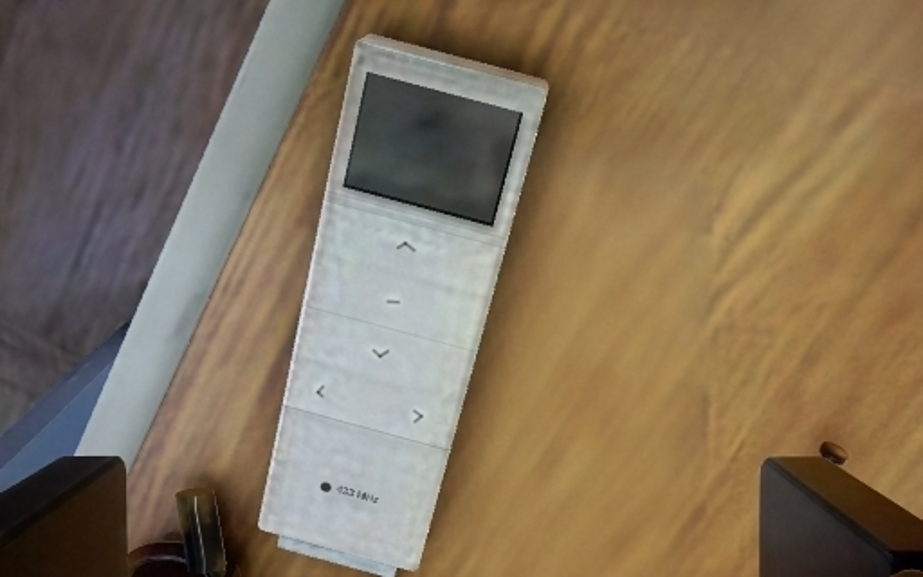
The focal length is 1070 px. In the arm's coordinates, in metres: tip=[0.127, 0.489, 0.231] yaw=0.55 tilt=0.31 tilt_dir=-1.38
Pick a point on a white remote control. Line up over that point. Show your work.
White remote control: pixel (365, 320)
Spot straight below the gripper: (515, 213)
Gap right in the picture ≈ -0.034 m
Gap up in the picture ≈ -0.023 m
Picture right, in the arm's axes = (cos(yaw), sin(yaw)) = (cos(0.55), sin(0.55)) = (0.853, 0.523)
Picture up, in the arm's axes = (-sin(yaw), cos(yaw)) = (-0.523, 0.853)
Move = gap right × picture right + gap up × picture up = -0.034 × (0.853, 0.523) + (-0.023) × (-0.523, 0.853) = (-0.017, -0.037) m
Target = tip + move = (0.127, 0.489) + (-0.017, -0.037) = (0.110, 0.452) m
Distance to move = √((-0.017)² + (-0.037)²) = 0.041 m
Lined up to begin with (within 0.02 m)? 0.041 ≥ 0.02, so no
